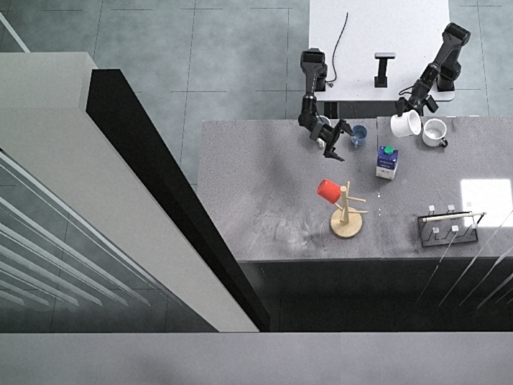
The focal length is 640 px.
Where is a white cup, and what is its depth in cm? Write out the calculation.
Pixel: (401, 128)
Endpoints: (391, 129), (420, 120)
Size in the image = √((420 − 391)² + (129 − 120)²) = 30 px
Real size ≈ 12.3 cm
Distance from the camera = focal length × real size ÷ size in the image = 640 × 12.3 ÷ 30 = 262.4 cm
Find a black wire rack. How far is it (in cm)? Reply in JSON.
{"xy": [435, 219], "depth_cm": 246.3}
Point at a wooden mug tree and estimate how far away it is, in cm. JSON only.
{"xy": [348, 221], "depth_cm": 261.9}
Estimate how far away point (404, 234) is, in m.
2.626
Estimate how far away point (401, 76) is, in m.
3.013
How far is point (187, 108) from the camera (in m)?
3.830
